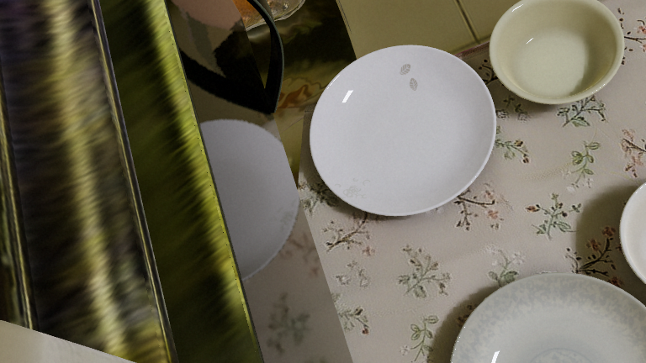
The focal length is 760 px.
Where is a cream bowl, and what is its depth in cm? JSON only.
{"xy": [563, 59], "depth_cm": 69.1}
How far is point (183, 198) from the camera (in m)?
0.343
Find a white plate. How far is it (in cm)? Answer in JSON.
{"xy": [368, 116], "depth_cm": 71.8}
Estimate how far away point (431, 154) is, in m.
0.689
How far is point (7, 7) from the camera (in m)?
0.394
